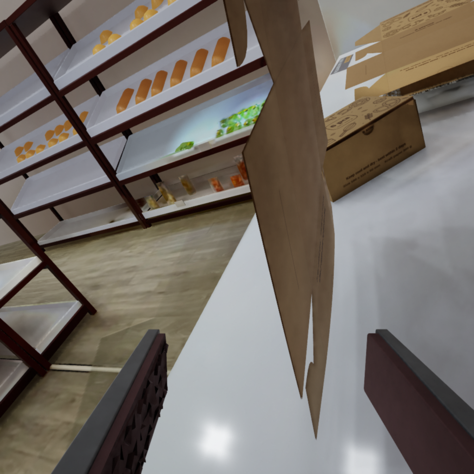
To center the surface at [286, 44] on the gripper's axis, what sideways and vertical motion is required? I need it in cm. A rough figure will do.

Right 2 cm, then up 13 cm.

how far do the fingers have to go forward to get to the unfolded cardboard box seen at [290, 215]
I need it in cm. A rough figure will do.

7 cm.

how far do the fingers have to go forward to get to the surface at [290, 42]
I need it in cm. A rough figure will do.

13 cm.

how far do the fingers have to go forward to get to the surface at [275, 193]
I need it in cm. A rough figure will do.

4 cm.

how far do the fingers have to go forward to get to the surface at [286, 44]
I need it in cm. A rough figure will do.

11 cm.

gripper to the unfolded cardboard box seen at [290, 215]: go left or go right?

Right.

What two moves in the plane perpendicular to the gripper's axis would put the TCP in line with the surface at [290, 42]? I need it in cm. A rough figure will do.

Right 2 cm, then up 14 cm.

